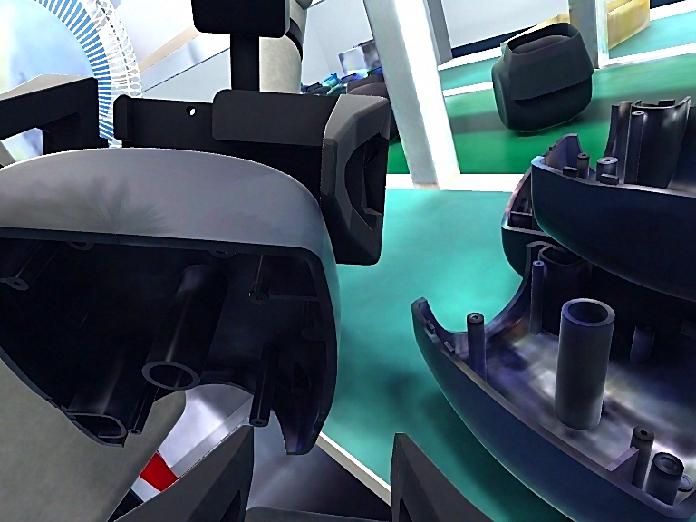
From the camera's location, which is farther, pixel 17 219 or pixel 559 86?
pixel 559 86

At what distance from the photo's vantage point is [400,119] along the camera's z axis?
1.551 ft

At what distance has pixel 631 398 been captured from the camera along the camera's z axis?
0.623 ft

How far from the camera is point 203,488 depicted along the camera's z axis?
0.07 metres

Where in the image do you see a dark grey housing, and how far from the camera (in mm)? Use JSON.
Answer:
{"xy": [258, 283], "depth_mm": 109}

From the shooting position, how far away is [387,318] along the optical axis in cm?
31.6

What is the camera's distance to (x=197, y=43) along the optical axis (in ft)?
5.04

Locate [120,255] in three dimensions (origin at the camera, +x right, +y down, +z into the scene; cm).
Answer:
(-8.3, -0.2, 15.3)

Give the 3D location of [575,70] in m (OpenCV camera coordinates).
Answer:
(0.261, -0.219, 0.482)

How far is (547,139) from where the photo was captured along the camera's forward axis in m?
0.52

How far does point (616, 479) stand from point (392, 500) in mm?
64

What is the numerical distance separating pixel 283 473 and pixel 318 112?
109.4 cm

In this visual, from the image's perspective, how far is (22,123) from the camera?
0.407 ft

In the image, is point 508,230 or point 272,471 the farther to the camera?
point 272,471

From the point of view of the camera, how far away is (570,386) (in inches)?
6.89

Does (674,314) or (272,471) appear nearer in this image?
(674,314)

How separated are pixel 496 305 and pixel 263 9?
0.729 ft

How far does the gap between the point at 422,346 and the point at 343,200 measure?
10.2cm

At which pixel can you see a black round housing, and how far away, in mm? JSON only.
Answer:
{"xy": [539, 82], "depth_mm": 492}
